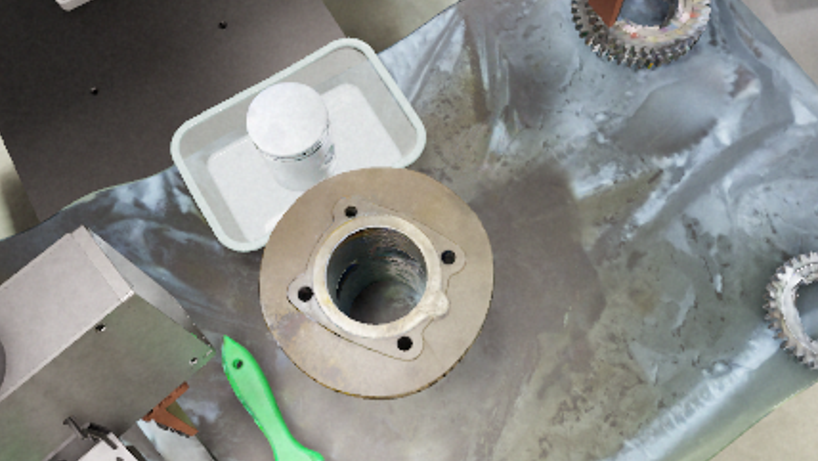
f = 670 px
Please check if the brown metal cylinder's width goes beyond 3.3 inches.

yes

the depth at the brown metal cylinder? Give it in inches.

Estimated at 14.7 inches.

